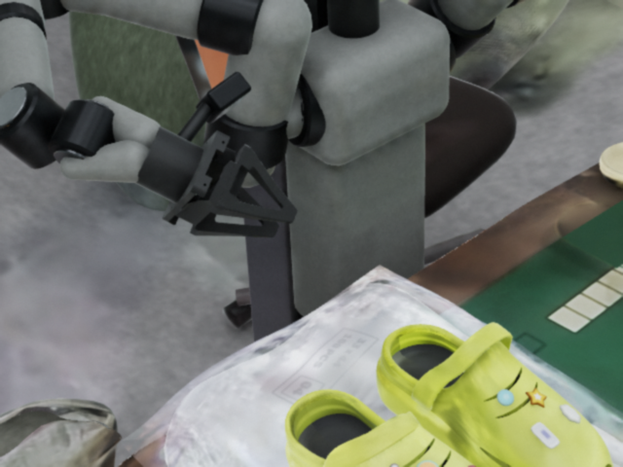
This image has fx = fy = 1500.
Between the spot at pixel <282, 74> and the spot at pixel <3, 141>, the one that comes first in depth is the spot at pixel <3, 141>.
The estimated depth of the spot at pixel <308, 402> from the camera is 1.43m.
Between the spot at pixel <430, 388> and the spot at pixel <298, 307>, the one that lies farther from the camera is the spot at pixel <298, 307>.
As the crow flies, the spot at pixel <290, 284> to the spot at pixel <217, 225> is 0.61m.
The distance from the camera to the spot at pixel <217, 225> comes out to 1.41m.
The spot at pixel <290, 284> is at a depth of 2.01m.
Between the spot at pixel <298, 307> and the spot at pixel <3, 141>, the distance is 0.65m.
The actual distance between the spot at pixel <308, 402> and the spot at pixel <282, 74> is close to 0.38m.
